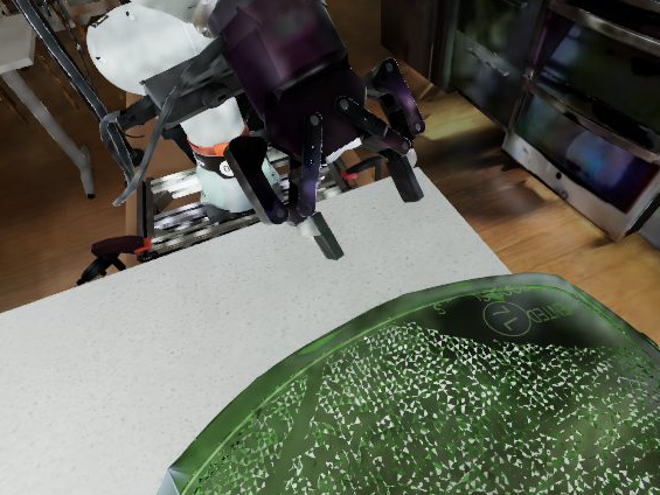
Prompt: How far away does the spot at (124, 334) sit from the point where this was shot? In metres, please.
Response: Somewhere near 0.50 m.

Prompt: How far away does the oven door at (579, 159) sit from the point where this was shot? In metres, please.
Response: Somewhere near 1.49 m.

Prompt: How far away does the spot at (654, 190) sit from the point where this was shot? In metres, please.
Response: Somewhere near 1.25 m.

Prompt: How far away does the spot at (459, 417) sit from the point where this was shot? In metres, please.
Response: Somewhere near 0.16 m.

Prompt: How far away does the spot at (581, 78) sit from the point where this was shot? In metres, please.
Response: Somewhere near 1.36 m.

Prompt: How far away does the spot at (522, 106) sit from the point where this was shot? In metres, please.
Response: Somewhere near 1.67 m.

